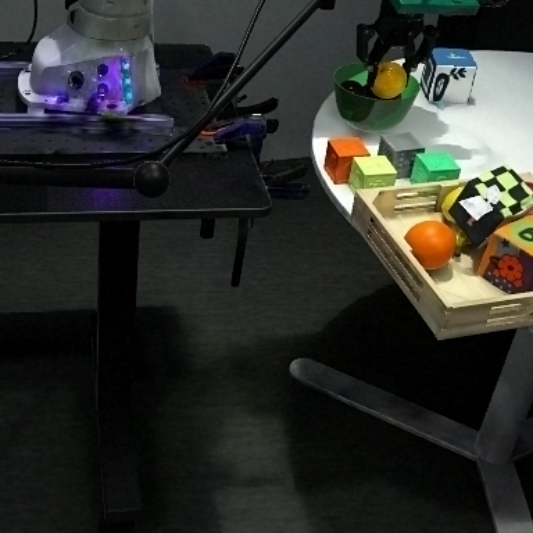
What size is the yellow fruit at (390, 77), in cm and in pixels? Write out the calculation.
Real size ≈ 6.2 cm
Endpoints: (384, 98), (396, 62)
Size in pixels = √((396 − 384)² + (98 − 62)²) = 38 px
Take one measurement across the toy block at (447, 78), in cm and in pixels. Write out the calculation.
Real size ≈ 11.1 cm
Endpoints: (442, 104), (454, 48)
Size in pixels = √((454 − 442)² + (104 − 48)²) = 57 px
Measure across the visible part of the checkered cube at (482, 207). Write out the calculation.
Real size ≈ 10.8 cm
Endpoints: (458, 226), (523, 179)
Size in pixels = √((523 − 458)² + (226 − 179)²) = 80 px
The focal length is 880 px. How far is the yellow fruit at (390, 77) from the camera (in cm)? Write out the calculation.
Depth = focal length × real size ÷ size in pixels = 880 × 6.2 ÷ 38 = 143.6 cm
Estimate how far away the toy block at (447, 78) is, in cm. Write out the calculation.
Depth = focal length × real size ÷ size in pixels = 880 × 11.1 ÷ 57 = 171.4 cm
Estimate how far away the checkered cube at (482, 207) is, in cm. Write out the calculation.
Depth = focal length × real size ÷ size in pixels = 880 × 10.8 ÷ 80 = 118.8 cm
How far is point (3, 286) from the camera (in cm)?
232.3
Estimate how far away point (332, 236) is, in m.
2.616
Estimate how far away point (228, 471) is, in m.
1.872
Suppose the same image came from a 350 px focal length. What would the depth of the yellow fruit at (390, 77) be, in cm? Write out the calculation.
Depth = focal length × real size ÷ size in pixels = 350 × 6.2 ÷ 38 = 57.1 cm
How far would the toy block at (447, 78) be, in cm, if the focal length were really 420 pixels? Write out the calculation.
Depth = focal length × real size ÷ size in pixels = 420 × 11.1 ÷ 57 = 81.8 cm
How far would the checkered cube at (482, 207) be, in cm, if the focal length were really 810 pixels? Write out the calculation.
Depth = focal length × real size ÷ size in pixels = 810 × 10.8 ÷ 80 = 109.3 cm
